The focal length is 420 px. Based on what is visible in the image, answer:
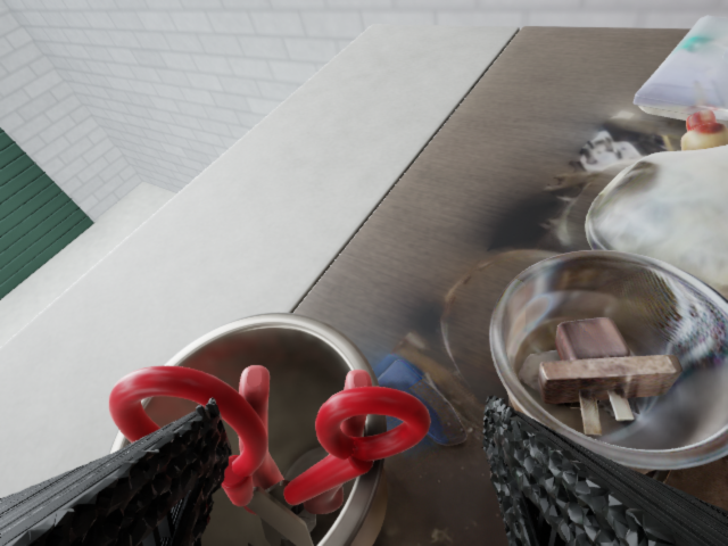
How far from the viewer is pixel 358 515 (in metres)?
0.169

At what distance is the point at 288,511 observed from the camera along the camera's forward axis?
0.708 feet

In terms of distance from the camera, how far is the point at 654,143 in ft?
1.555

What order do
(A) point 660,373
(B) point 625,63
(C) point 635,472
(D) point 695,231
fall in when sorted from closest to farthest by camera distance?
(C) point 635,472 → (A) point 660,373 → (D) point 695,231 → (B) point 625,63

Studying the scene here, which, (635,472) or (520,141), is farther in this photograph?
(520,141)

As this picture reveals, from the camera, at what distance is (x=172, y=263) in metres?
0.531

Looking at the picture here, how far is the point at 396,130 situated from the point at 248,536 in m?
0.521

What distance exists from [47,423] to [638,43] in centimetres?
88.7

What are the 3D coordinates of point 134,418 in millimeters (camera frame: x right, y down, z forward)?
(-76, 48, 139)

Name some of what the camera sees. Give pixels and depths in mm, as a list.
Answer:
- red handled scissors (274,520): 222 mm
- brown block (578,375): 241 mm

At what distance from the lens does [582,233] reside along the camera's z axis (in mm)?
418

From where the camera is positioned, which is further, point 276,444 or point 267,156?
point 267,156

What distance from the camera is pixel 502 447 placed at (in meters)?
0.096

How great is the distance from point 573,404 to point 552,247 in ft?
0.629

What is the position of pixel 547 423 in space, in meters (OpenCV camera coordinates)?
(0.096, 0.079, 0.219)

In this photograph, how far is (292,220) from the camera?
53.2cm

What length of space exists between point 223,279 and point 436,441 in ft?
1.003

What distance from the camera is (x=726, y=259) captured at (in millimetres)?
288
